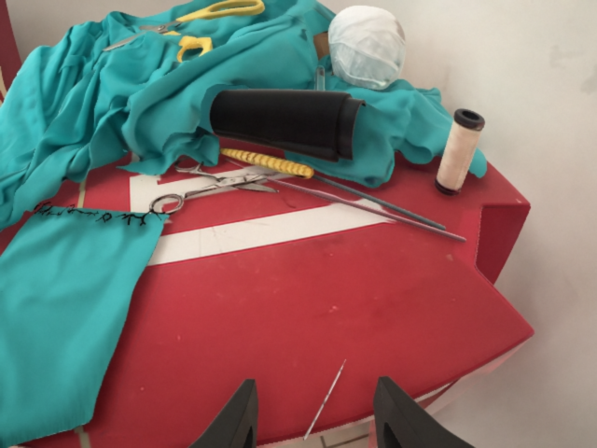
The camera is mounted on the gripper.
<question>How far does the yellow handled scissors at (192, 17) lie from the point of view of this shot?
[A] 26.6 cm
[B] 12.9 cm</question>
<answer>[A] 26.6 cm</answer>
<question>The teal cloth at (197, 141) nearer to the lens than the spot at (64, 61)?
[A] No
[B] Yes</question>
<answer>[B] Yes</answer>
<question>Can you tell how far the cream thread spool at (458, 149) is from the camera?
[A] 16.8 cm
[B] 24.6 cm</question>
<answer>[A] 16.8 cm</answer>
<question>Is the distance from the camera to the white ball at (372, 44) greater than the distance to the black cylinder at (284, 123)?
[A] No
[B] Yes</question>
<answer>[B] Yes</answer>
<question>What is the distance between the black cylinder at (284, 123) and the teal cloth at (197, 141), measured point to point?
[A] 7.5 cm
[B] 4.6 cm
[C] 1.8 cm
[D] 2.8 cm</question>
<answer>[A] 7.5 cm</answer>
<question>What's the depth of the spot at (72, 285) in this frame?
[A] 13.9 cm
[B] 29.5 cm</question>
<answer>[A] 13.9 cm</answer>
